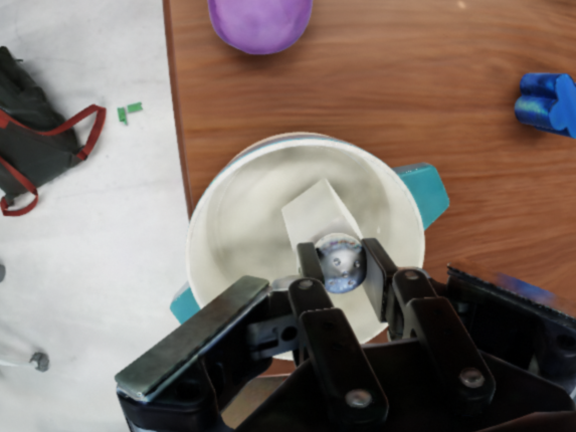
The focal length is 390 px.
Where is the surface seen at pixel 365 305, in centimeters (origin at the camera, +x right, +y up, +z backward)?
(4.8, -5.6, -23.6)

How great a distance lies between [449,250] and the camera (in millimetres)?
267

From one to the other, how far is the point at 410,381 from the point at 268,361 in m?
0.054

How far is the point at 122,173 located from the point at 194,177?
2.783 feet

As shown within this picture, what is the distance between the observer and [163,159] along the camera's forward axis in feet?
3.228

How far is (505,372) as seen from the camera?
0.267 ft

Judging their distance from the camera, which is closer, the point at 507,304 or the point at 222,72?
the point at 507,304

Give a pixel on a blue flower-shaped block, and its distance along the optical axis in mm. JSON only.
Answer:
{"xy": [556, 104], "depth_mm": 197}

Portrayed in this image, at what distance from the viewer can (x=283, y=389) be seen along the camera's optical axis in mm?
85

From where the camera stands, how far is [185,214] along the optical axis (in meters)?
1.036

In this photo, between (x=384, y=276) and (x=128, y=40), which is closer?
(x=384, y=276)

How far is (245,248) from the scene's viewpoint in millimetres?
253

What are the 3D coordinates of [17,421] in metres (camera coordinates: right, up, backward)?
(-1.189, -0.948, -1.298)

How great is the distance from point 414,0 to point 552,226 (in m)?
0.203

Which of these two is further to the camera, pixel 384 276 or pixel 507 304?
pixel 384 276

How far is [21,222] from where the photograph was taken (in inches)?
39.87

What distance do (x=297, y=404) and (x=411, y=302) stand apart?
45 mm

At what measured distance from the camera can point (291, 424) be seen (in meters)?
0.074
